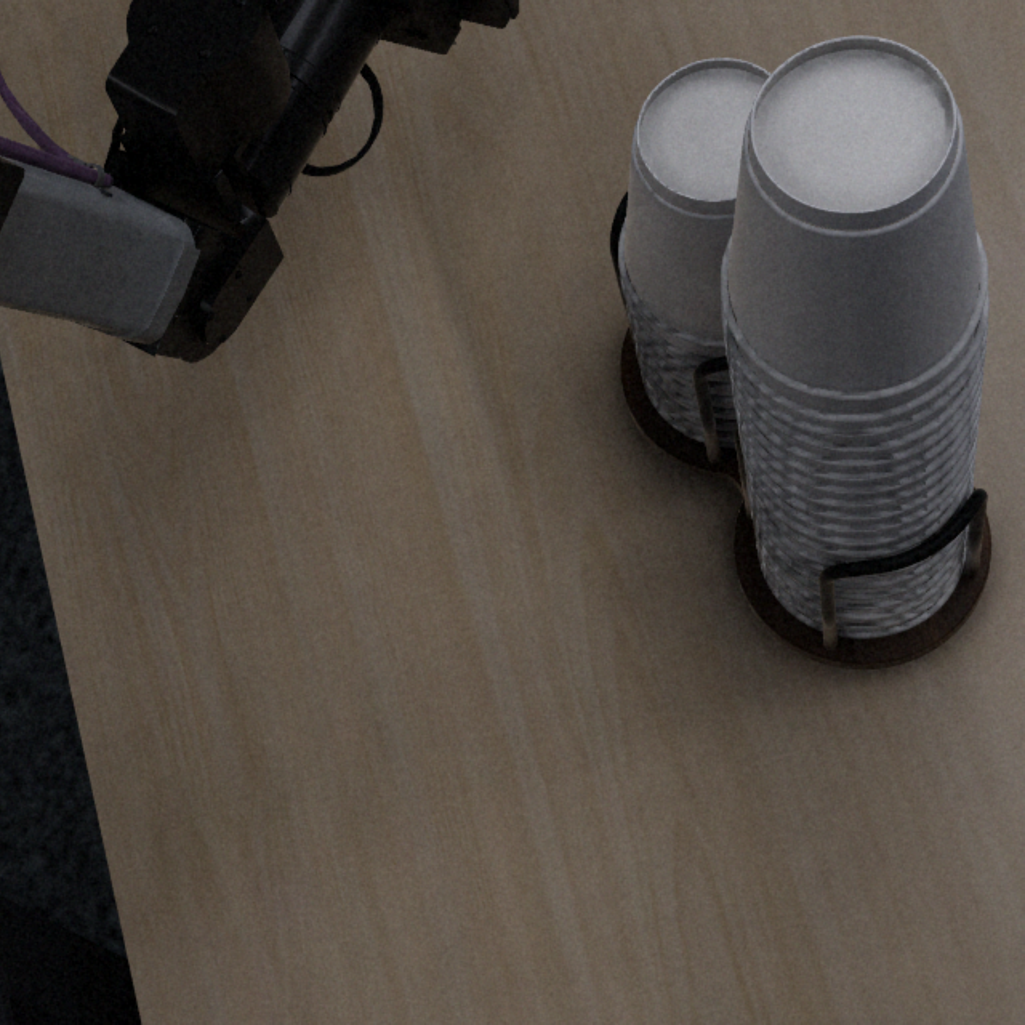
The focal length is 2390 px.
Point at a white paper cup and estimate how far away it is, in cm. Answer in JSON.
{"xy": [860, 125], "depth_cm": 70.9}
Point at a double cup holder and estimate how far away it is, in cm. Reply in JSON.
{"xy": [723, 463], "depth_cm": 108.3}
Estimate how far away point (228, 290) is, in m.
1.01
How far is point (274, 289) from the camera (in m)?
1.18
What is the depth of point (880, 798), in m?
1.03
